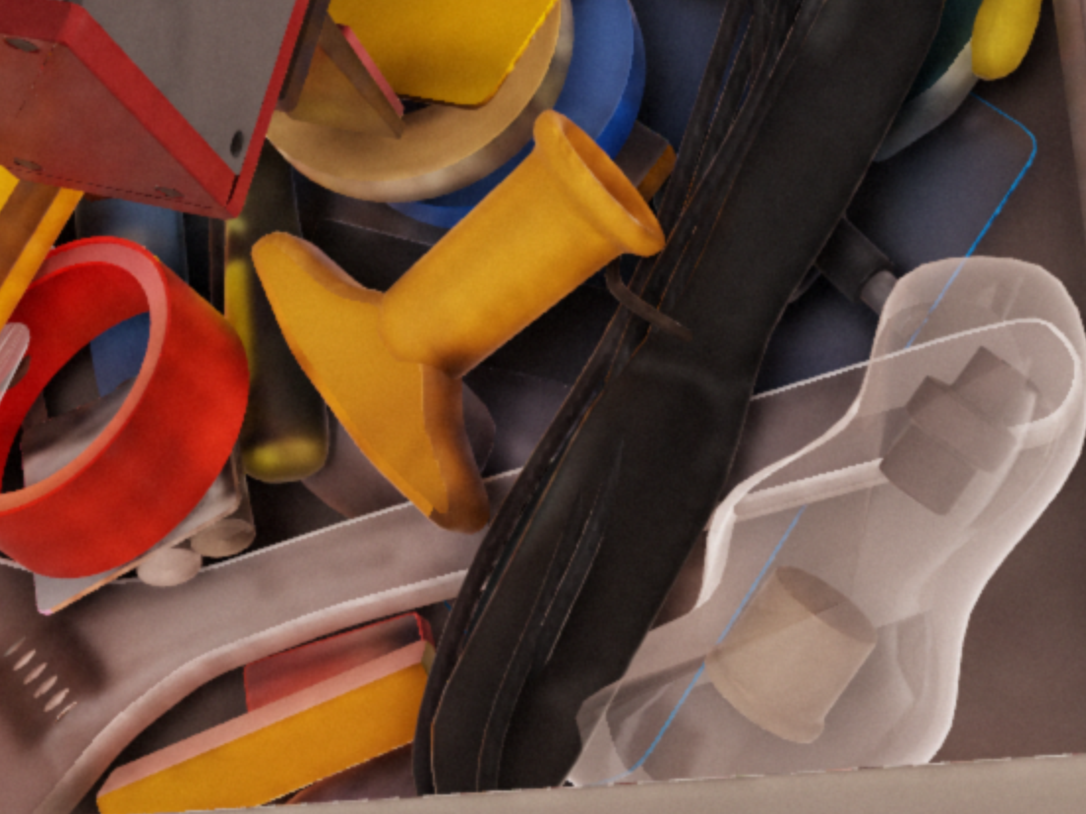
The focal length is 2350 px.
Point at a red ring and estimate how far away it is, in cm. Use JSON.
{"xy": [138, 449], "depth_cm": 46.9}
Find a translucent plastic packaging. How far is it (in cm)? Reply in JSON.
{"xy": [904, 565], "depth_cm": 44.0}
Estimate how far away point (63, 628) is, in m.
0.496
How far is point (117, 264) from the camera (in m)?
0.498
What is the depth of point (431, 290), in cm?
47.1
